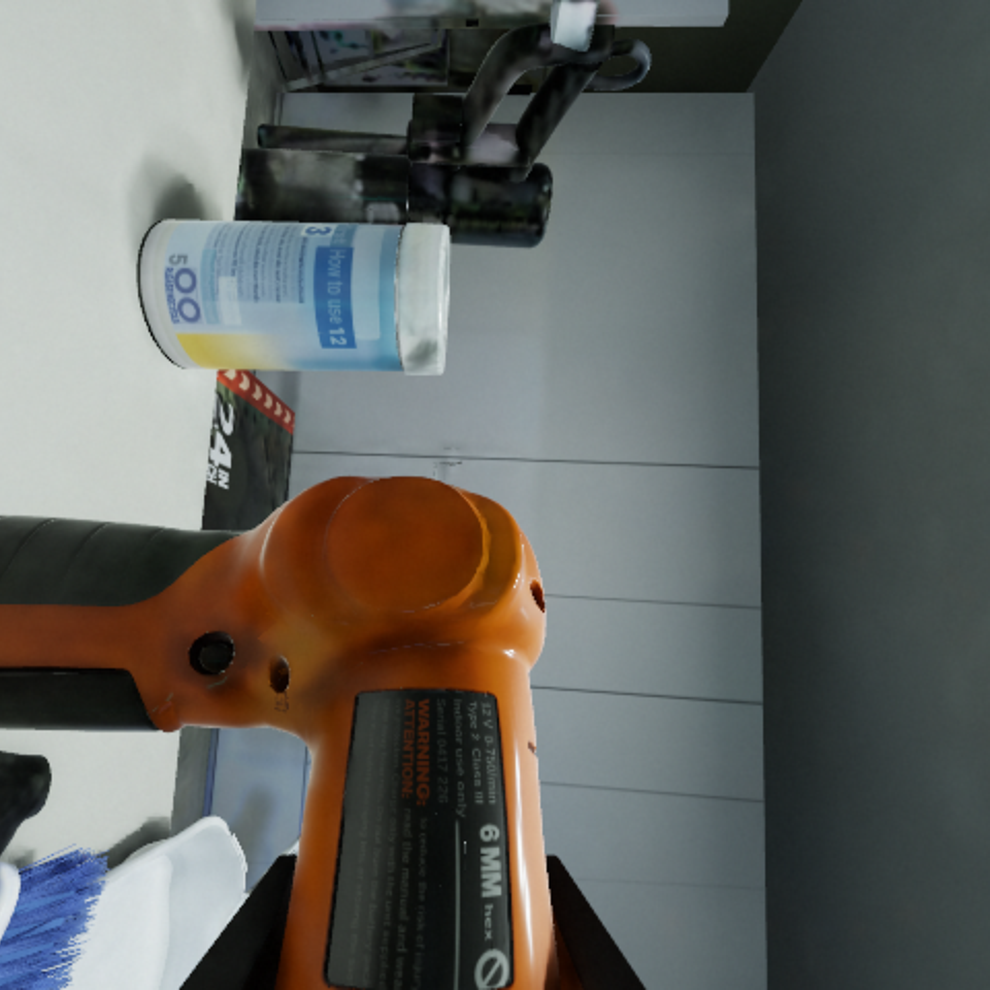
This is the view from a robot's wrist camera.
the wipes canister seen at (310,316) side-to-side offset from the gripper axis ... 8.1 cm left.
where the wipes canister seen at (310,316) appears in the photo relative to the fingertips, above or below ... Above.
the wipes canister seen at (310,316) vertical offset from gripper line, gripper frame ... 14.0 cm up.
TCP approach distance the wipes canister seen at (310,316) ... 27.5 cm.
